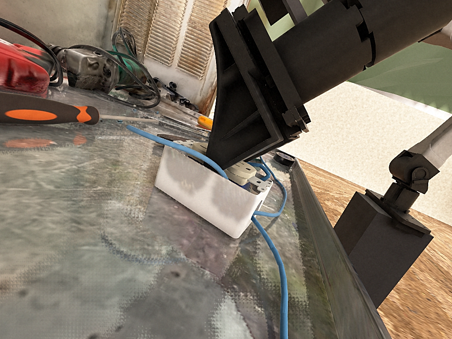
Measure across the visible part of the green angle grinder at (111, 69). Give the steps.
Actual span ≈ 14.5 cm
Opposite edges: (74, 87), (137, 58)
Apparent span = √((137 - 74)² + (87 - 58)²) = 69 px
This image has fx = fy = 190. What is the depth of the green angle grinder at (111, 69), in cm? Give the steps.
Depth = focal length × actual span / apparent span = 190 × 14.5 / 69 = 39.9 cm
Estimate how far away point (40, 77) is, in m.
0.278
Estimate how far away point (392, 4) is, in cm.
11.7
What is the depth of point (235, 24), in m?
0.141
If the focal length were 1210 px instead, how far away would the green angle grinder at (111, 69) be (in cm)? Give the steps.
Depth = focal length × actual span / apparent span = 1210 × 14.5 / 69 = 254.3 cm
